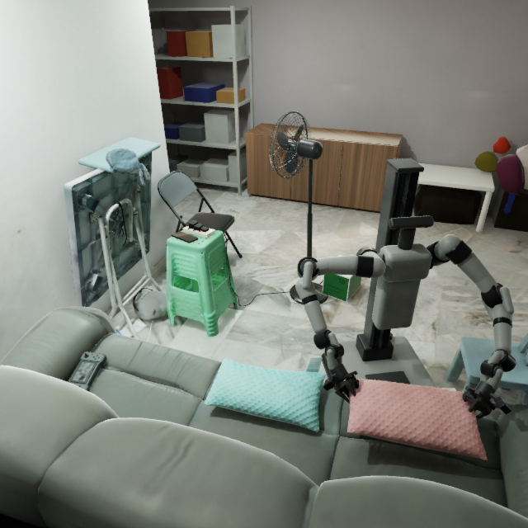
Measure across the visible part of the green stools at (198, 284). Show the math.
Real span ≈ 43.0 cm
Endpoints: (166, 287), (233, 281)
Apparent span = sqrt((233 - 166)^2 + (287 - 281)^2) = 67 px
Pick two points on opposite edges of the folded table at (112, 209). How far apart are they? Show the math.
Real span ≈ 100.6 cm
Endpoints: (111, 145), (114, 313)
Apparent span = sqrt((114 - 111)^2 + (313 - 145)^2) = 168 px
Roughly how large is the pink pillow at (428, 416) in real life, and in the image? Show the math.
Real span ≈ 42.5 cm
Endpoints: (349, 400), (477, 426)
Apparent span = sqrt((477 - 349)^2 + (426 - 400)^2) = 131 px
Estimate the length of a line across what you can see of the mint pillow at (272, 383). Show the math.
Real span ≈ 41.3 cm
Endpoints: (218, 370), (320, 395)
Apparent span = sqrt((320 - 218)^2 + (395 - 370)^2) = 105 px
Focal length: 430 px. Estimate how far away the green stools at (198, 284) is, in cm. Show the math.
Depth = focal length * real span / apparent span = 430 * 43.0 / 67 = 276.0 cm
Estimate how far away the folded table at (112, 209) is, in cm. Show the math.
Depth = focal length * real span / apparent span = 430 * 100.6 / 168 = 257.5 cm
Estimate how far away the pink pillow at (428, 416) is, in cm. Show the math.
Depth = focal length * real span / apparent span = 430 * 42.5 / 131 = 139.5 cm
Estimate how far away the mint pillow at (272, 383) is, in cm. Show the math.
Depth = focal length * real span / apparent span = 430 * 41.3 / 105 = 169.1 cm
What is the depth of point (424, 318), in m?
2.858
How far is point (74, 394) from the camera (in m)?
1.108
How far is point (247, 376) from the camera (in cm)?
169.8
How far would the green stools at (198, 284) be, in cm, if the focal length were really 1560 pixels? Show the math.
Depth = focal length * real span / apparent span = 1560 * 43.0 / 67 = 1001.2 cm
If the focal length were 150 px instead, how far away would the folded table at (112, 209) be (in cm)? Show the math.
Depth = focal length * real span / apparent span = 150 * 100.6 / 168 = 89.8 cm
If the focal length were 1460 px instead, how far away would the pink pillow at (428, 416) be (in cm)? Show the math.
Depth = focal length * real span / apparent span = 1460 * 42.5 / 131 = 473.7 cm
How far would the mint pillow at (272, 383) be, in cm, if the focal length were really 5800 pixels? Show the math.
Depth = focal length * real span / apparent span = 5800 * 41.3 / 105 = 2281.3 cm
